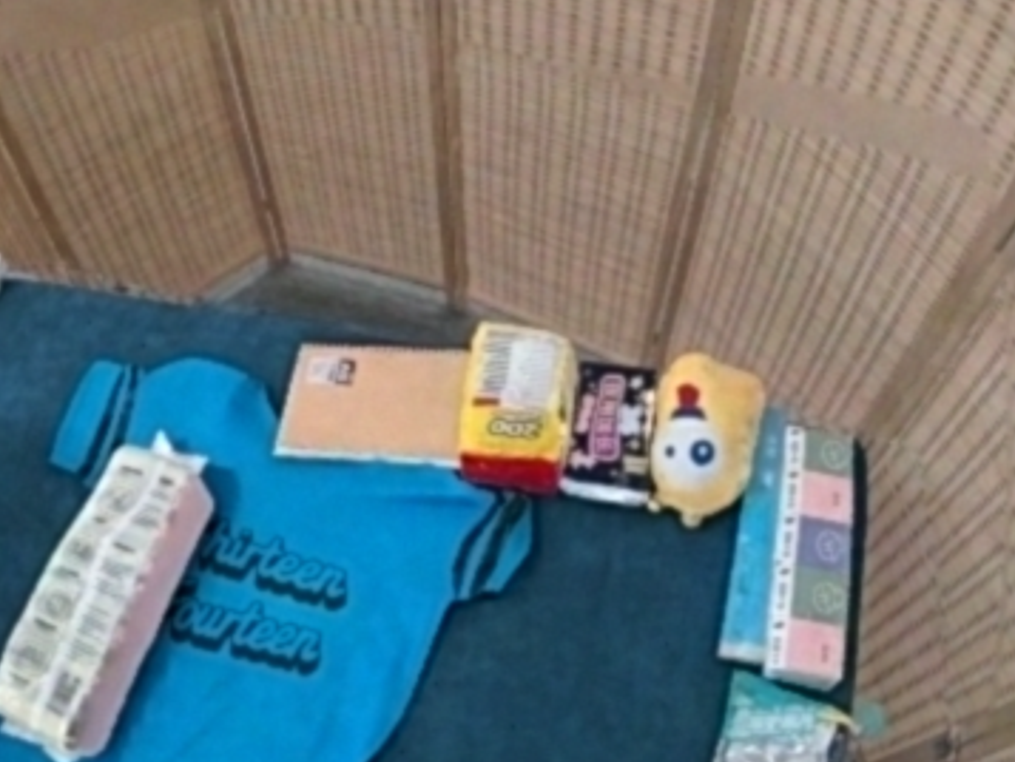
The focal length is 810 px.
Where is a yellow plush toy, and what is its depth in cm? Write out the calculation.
Location: (712, 470)
Edge pixels: (685, 522), (717, 361)
Span in the image = sqrt((717 - 685)^2 + (522 - 361)^2) = 164 px
Actual span: about 16.7 cm
Depth = focal length * actual span / span in the image = 810 * 16.7 / 164 = 82.5 cm
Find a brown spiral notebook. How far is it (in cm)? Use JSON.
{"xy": [368, 388], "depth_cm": 89.7}
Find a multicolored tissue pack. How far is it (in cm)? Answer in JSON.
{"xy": [806, 626], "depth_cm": 73.9}
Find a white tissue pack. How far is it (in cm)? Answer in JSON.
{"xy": [149, 550], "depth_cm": 72.5}
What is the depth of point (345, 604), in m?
0.786
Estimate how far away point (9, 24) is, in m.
1.070
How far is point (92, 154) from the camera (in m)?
1.397
